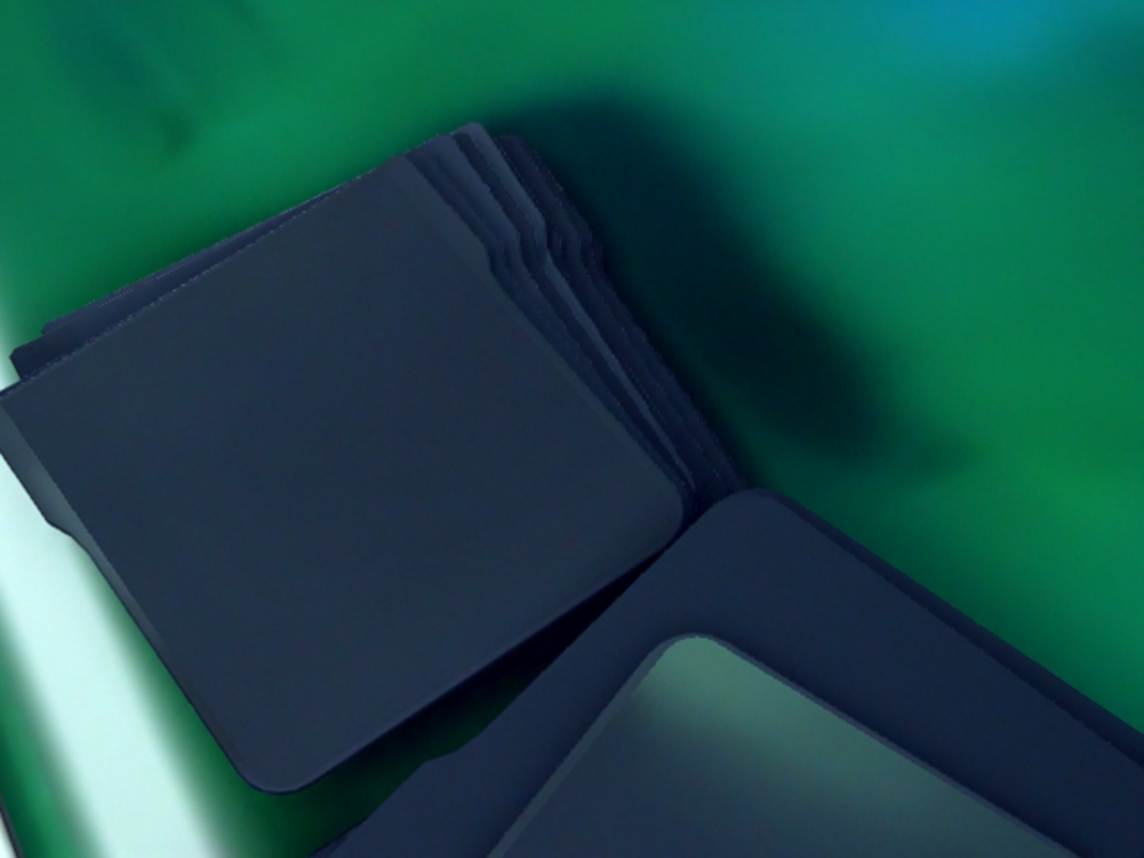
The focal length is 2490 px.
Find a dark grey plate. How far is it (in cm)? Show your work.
Location: (292, 426)
Edges: (127, 610), (541, 334)
Apparent span = √((541 - 127)² + (610 - 334)²) = 498 px
Real span ≈ 12.7 cm
Depth = focal length × real span / apparent span = 2490 × 12.7 / 498 = 63.5 cm
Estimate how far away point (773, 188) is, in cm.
69.7
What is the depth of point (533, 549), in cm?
60.8
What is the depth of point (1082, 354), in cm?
65.4
